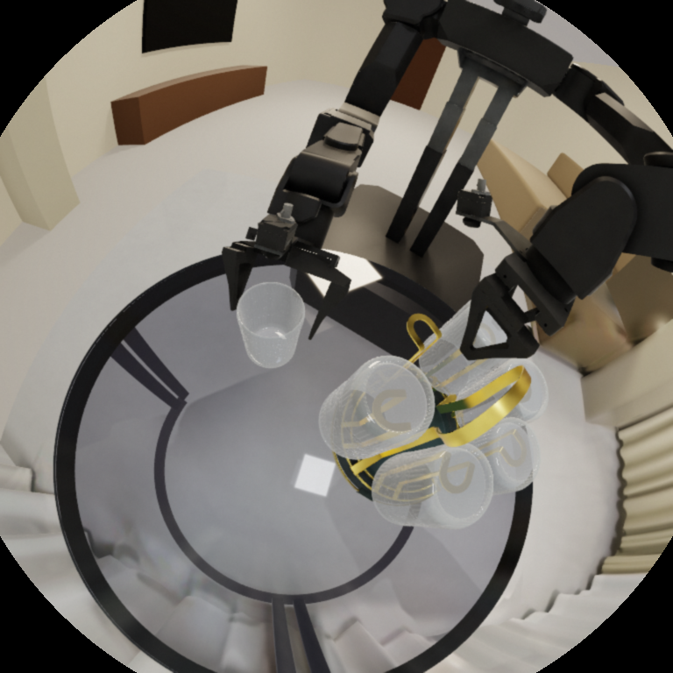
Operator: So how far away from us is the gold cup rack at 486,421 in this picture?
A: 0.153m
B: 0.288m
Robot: A
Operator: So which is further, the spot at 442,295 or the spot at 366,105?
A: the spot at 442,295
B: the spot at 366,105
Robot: A
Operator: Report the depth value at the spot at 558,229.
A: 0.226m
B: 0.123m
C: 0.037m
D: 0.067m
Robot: B
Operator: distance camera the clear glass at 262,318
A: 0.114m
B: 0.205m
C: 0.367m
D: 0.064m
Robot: C
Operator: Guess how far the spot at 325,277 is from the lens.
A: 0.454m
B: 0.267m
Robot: B
